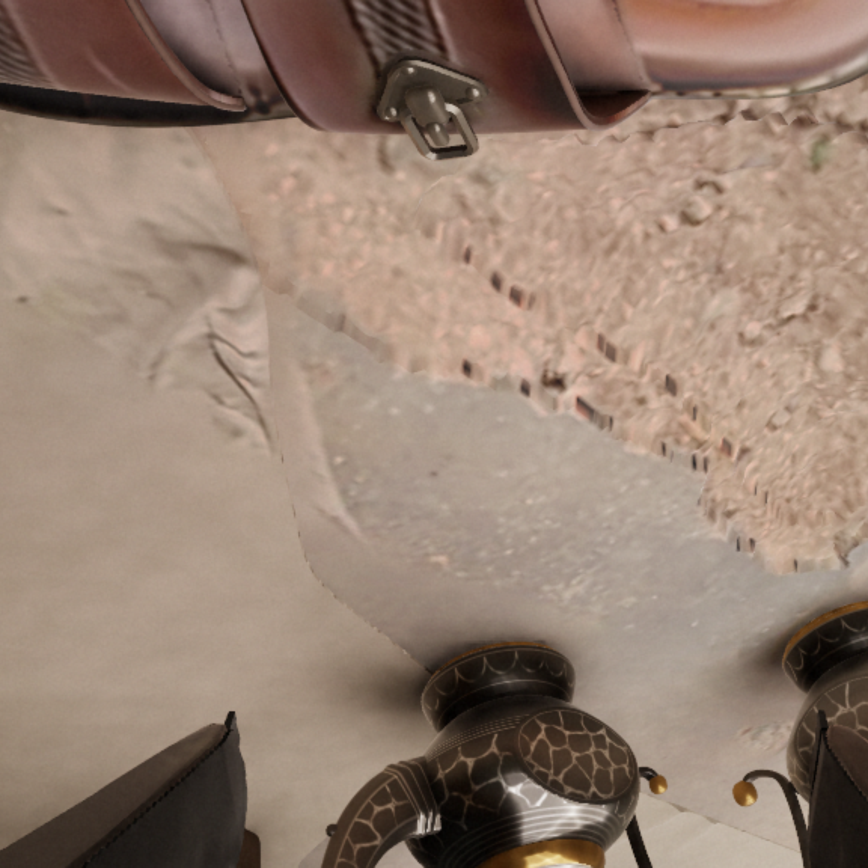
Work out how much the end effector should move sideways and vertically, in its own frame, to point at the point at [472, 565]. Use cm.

3.5 cm left; 12.6 cm down

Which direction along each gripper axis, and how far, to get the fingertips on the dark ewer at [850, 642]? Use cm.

14.6 cm right; 20.2 cm down; 31.5 cm forward

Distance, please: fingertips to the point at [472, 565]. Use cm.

29.3 cm

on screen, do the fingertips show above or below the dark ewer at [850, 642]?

below

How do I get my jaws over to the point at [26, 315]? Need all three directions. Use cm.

15.0 cm left; 0.8 cm up; 17.6 cm forward

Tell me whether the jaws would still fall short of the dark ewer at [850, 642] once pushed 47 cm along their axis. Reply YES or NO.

NO

